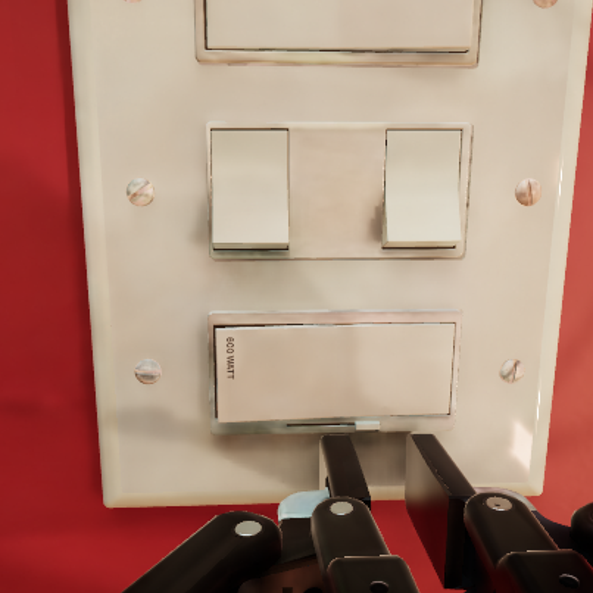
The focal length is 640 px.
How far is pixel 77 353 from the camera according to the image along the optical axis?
167 mm

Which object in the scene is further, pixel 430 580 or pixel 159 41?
pixel 430 580

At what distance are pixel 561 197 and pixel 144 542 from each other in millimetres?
146

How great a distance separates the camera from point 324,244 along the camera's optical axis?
0.158 m

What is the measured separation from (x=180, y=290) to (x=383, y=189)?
0.056 metres

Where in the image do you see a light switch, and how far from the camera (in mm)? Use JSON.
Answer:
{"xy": [242, 177], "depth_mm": 153}

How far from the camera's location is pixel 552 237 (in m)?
0.164

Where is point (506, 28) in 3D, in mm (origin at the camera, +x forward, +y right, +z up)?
(153, 49, 63)

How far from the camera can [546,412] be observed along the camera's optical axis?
17.4cm

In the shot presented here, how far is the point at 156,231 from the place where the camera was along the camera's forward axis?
0.156 metres

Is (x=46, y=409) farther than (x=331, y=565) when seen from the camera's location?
Yes

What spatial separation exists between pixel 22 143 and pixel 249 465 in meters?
0.100

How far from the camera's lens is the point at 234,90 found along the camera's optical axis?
0.151m

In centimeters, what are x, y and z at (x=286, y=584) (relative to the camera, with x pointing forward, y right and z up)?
(11.2, -0.2, -5.1)

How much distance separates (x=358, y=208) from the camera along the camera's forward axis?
15.7 cm

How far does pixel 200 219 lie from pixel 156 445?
0.061 meters

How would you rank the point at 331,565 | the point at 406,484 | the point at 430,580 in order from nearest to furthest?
the point at 331,565 → the point at 406,484 → the point at 430,580

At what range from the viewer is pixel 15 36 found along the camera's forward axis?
15.1 cm
